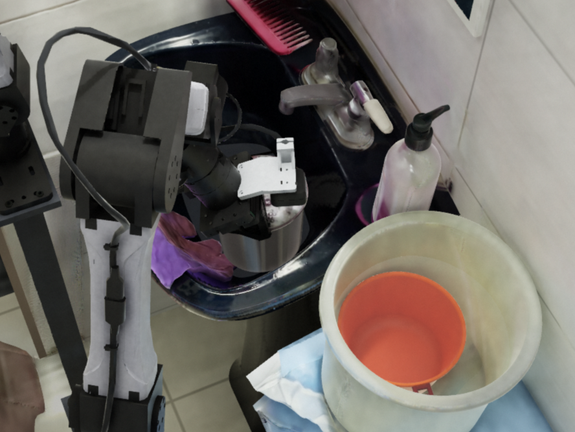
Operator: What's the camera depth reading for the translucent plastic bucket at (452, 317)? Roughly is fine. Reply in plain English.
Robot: The distance from the camera to the translucent plastic bucket at (452, 317) is 1.3 metres.
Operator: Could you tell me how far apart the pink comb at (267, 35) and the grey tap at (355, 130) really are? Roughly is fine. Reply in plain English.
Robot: A straight line from the pink comb at (267, 35) to the grey tap at (355, 130) would be 0.2 metres long.
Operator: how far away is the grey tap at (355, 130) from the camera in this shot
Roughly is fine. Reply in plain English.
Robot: The camera sees the grey tap at (355, 130) at a depth of 1.4 metres.
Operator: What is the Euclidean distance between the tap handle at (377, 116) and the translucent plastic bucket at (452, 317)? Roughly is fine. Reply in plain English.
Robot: Measured point to point, the tap handle at (377, 116) and the translucent plastic bucket at (452, 317) are 0.3 metres apart.
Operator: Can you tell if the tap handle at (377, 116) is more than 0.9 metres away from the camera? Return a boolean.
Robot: True
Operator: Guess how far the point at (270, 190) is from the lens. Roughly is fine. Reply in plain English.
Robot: The depth of the point at (270, 190) is 1.2 metres.
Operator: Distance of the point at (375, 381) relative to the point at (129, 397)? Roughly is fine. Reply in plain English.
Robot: The straight-line distance between the point at (129, 397) and the point at (375, 381) is 0.3 metres.
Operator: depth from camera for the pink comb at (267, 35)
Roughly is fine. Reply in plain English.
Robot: The distance between the lens and the pink comb at (267, 35) is 1.5 metres.
